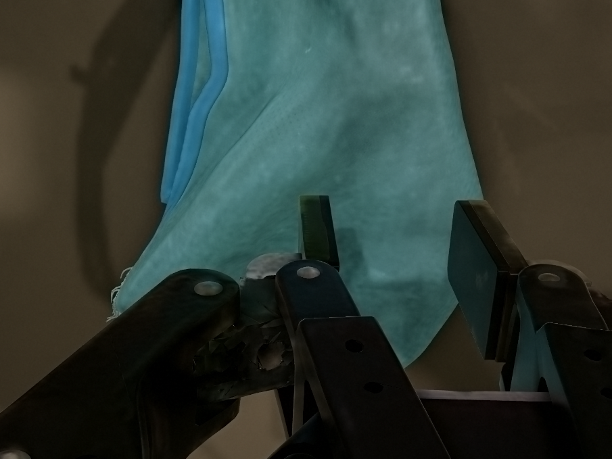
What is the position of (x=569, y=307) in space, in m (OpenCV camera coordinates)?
(0.045, 0.013, 0.119)

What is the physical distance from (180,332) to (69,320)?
6.63 inches

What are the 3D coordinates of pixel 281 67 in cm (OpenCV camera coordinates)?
(-0.7, -4.7, 19.9)

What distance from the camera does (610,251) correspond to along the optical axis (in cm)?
25.7

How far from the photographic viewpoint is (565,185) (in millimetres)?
242

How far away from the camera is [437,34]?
0.590ft

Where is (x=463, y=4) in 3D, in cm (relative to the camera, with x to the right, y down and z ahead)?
(4.7, -6.7, 20.8)

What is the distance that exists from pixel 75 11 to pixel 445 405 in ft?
0.54

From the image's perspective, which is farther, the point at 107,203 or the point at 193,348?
the point at 107,203

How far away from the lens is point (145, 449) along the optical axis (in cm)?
9.8

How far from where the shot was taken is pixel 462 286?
0.532 feet

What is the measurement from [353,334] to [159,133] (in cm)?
14.2

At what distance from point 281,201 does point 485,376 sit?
0.14m

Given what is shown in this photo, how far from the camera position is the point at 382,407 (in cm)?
8.7

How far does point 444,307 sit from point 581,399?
151 millimetres

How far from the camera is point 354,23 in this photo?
0.567 ft

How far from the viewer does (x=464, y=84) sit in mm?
221

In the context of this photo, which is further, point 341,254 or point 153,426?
point 341,254

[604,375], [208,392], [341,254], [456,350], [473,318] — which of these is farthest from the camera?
[456,350]

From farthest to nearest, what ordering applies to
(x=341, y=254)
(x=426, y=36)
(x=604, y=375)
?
(x=341, y=254), (x=426, y=36), (x=604, y=375)

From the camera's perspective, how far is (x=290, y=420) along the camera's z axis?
0.12 m

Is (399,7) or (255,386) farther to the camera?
(399,7)

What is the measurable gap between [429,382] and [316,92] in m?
0.15
